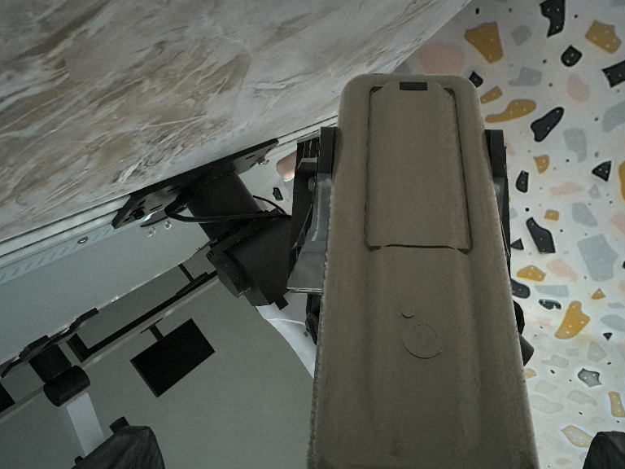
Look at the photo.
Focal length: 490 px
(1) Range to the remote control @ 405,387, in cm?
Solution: roughly 9.8 centimeters
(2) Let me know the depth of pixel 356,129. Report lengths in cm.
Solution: roughly 14.6 centimeters
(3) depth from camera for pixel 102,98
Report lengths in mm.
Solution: roughly 251 millimeters
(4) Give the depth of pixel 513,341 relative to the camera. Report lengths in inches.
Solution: roughly 4.2 inches
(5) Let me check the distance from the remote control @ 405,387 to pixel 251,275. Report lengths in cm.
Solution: roughly 37.9 centimeters
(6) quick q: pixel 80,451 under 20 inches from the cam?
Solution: no
